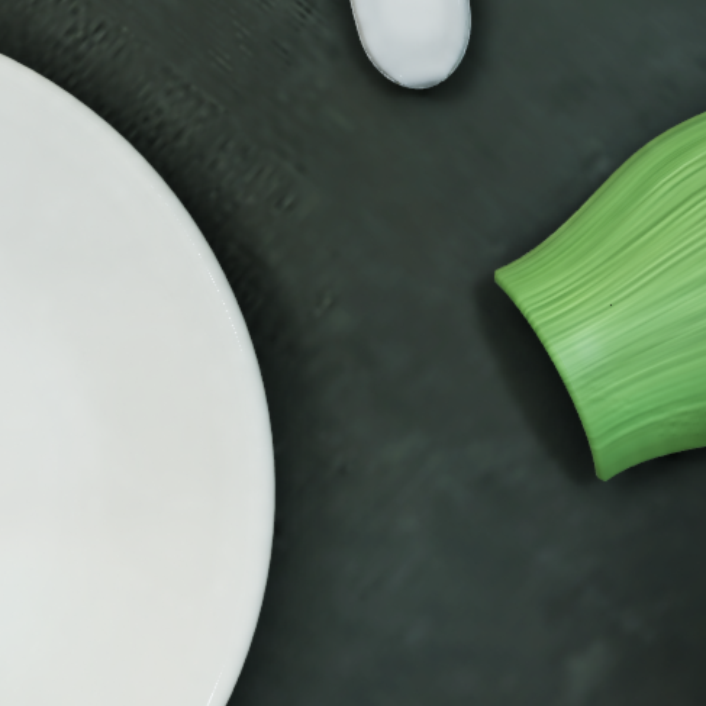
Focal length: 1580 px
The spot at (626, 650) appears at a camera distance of 7in.
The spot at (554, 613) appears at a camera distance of 7in.
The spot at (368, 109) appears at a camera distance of 7in.
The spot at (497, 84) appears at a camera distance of 7in.
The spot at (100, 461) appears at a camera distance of 7in.
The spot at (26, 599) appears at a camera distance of 7in.
